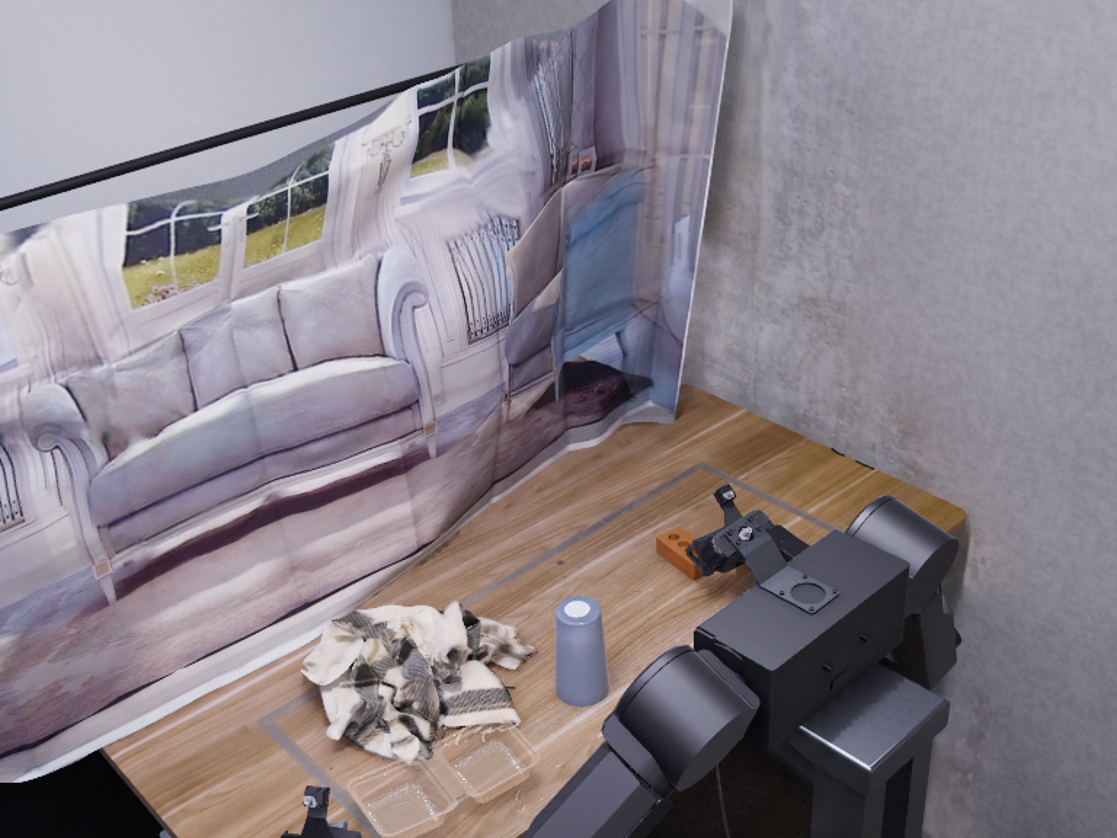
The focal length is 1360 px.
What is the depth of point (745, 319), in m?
2.84
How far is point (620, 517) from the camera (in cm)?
260.9
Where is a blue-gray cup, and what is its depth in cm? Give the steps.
Pixel: (583, 649)
Endpoints: (582, 596), (582, 706)
Apparent size = 706 - 596 = 110 px
Real size: about 17.8 cm
Distance = focal length * real size / apparent size = 1360 * 17.8 / 110 = 220.1 cm
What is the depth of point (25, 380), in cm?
190.7
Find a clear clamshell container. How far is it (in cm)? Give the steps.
Pixel: (409, 805)
Endpoints: (366, 816), (529, 740)
Apparent size = sqrt((529 - 366)^2 + (816 - 740)^2) = 180 px
Real size: about 26.1 cm
Distance = focal length * real size / apparent size = 1360 * 26.1 / 180 = 197.2 cm
